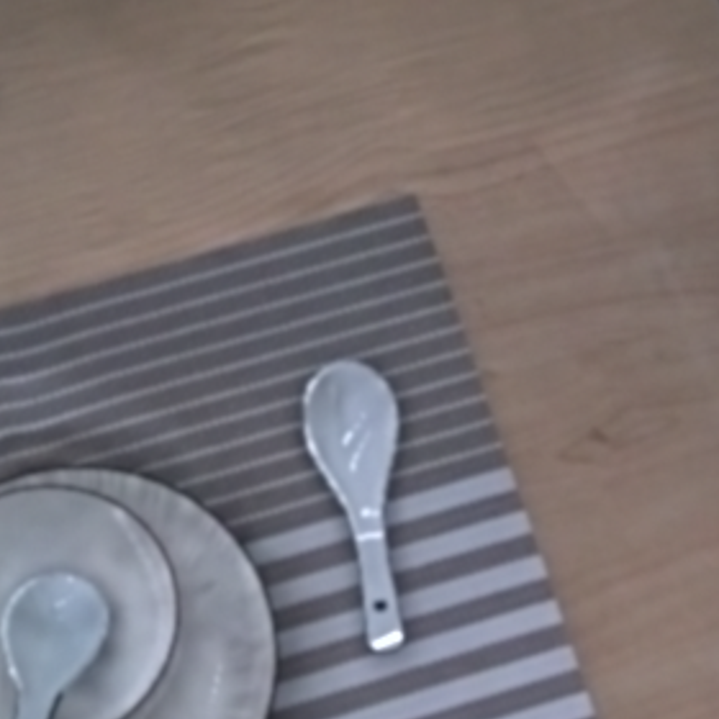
### Work out how far the spot at pixel (x=358, y=440) is from the camera's viewpoint.
approximately 84.0 cm

### Tell me the distance between the camera and the spot at pixel (x=44, y=440).
approximately 85.3 cm

### Compute the norm of the vector from the spot at pixel (x=358, y=440) to the spot at pixel (x=283, y=668).
approximately 11.3 cm

### Can you measure the spot at pixel (x=44, y=440) to the spot at pixel (x=448, y=463)?
approximately 19.0 cm

### For this image, determine the depth of the spot at pixel (x=440, y=668).
approximately 80.0 cm

